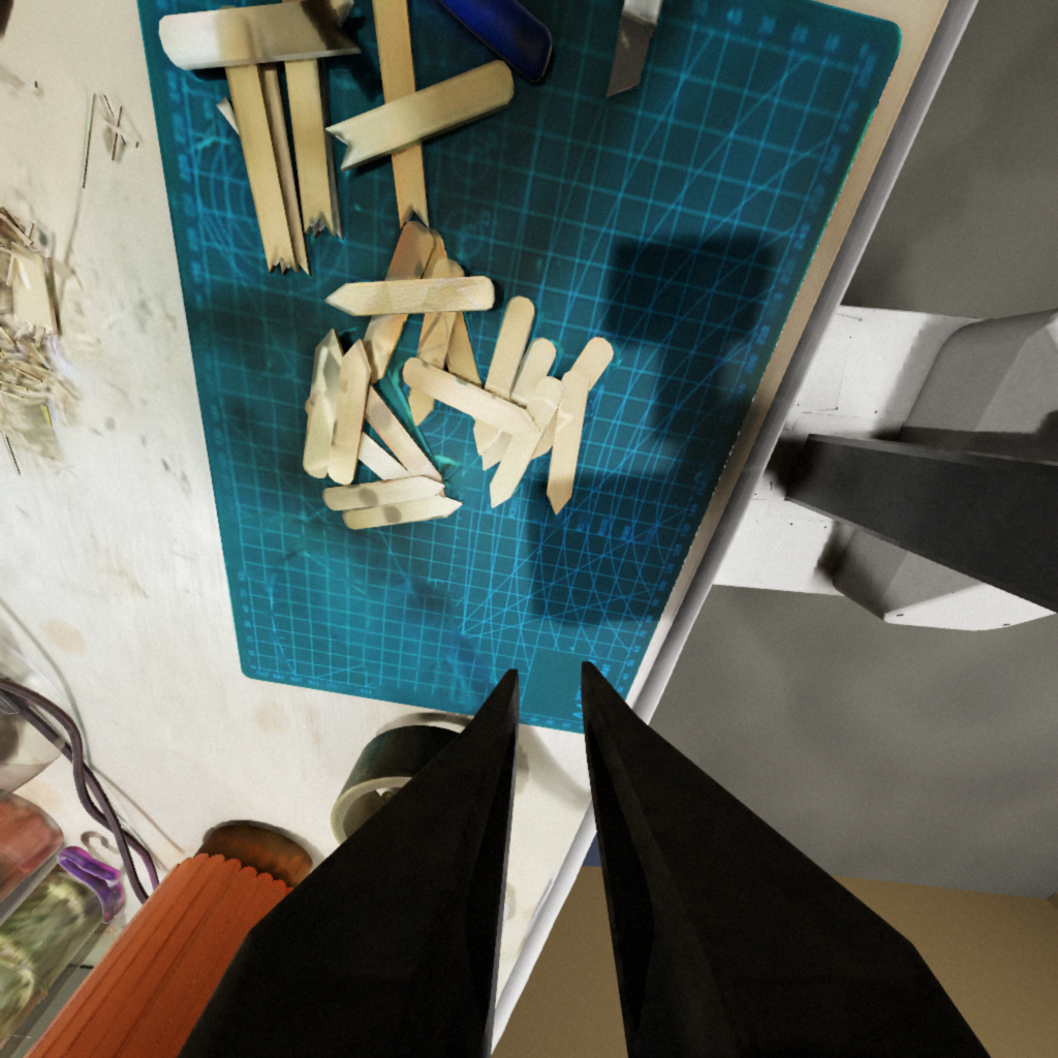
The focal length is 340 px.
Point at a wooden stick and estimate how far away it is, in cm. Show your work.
Pixel: (538, 409)
Opposite edges: (491, 508), (556, 379)
Size in pixels = √((556 − 491)² + (508 − 379)²) = 144 px
Physical size ≈ 6.0 cm
Depth = focal length × physical size ÷ size in pixels = 340 × 6.0 ÷ 144 = 14.2 cm
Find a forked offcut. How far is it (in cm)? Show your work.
Pixel: (391, 134)
Opposite edges: (347, 145), (512, 79)
Size in pixels = √((512 − 347)² + (145 − 79)²) = 178 px
Physical size ≈ 5.5 cm
Depth = focal length × physical size ÷ size in pixels = 340 × 5.5 ÷ 178 = 10.5 cm
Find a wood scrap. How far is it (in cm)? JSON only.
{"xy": [30, 269], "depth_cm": 12.7}
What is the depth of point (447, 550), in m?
0.165
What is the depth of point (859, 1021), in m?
0.026
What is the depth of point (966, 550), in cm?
36.1
